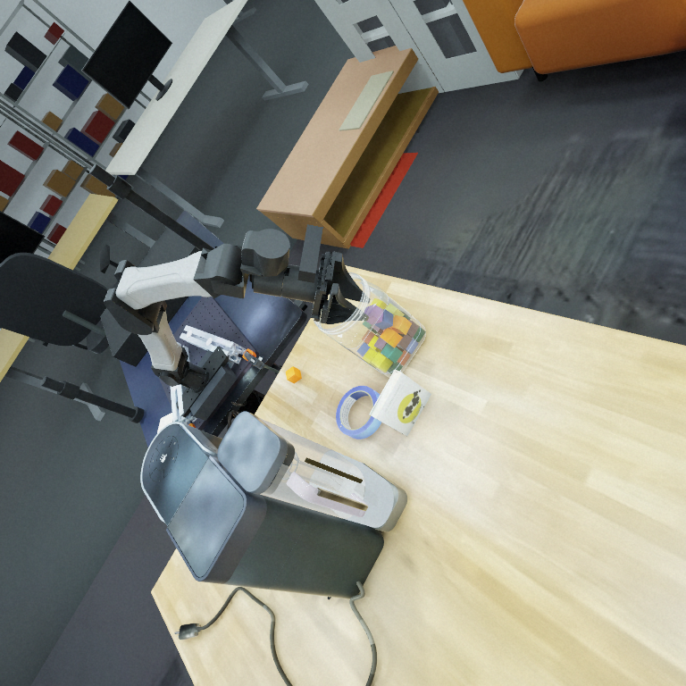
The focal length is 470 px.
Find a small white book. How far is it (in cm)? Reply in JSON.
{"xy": [395, 398], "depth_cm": 79.6}
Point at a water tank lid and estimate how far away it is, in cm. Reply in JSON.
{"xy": [257, 442], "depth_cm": 61.9}
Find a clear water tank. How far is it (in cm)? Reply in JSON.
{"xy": [353, 501], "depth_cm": 63.2}
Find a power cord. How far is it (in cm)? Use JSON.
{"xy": [183, 629], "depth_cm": 95.9}
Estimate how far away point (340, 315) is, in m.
0.833
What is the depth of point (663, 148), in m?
1.592
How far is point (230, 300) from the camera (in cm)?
145.7
